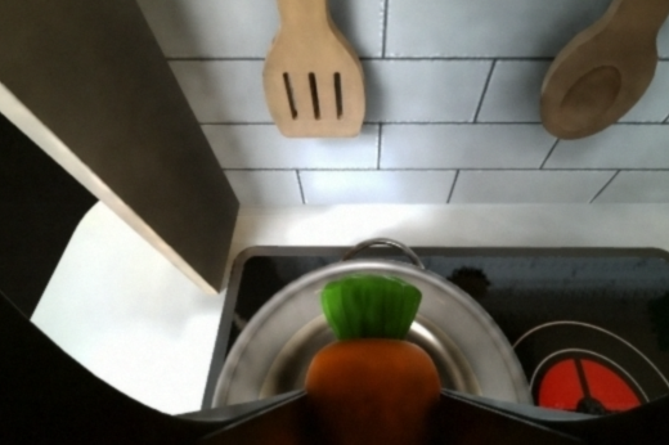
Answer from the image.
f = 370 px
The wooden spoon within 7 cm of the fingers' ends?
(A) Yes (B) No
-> (B)
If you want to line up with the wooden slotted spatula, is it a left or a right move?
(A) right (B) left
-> (B)
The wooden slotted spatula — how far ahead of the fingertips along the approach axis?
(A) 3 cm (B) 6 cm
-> (B)
